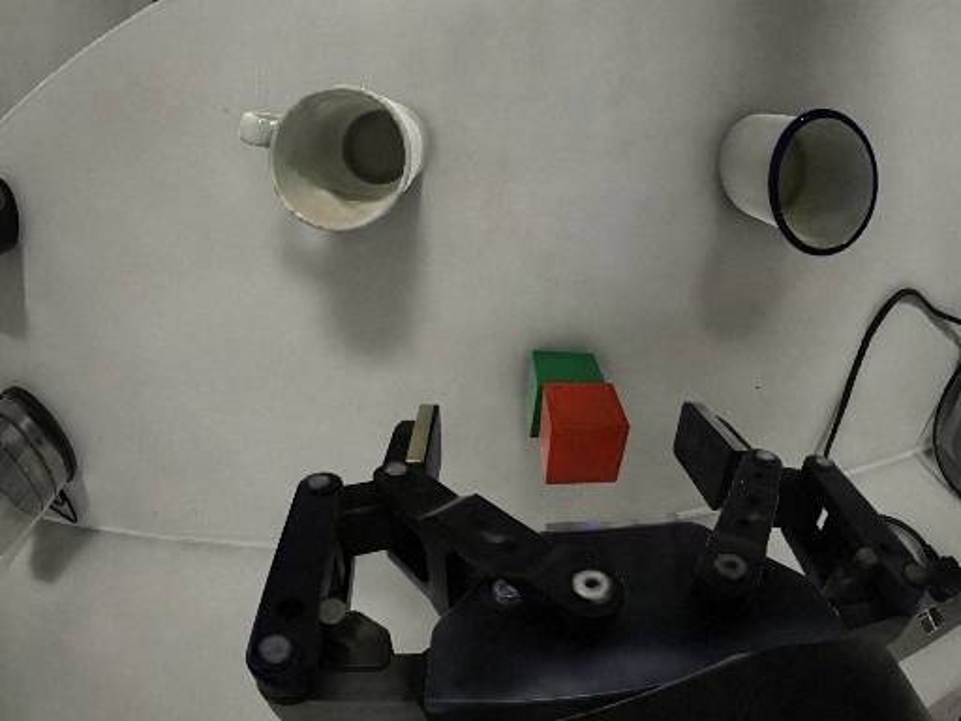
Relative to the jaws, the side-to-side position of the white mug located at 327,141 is 120 mm left.
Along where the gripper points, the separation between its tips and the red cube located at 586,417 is 97 mm.
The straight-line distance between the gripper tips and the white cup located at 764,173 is 198 mm.
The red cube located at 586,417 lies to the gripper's right.
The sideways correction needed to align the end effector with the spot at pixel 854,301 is 321 mm right.
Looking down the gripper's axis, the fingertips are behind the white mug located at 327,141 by 124 mm.
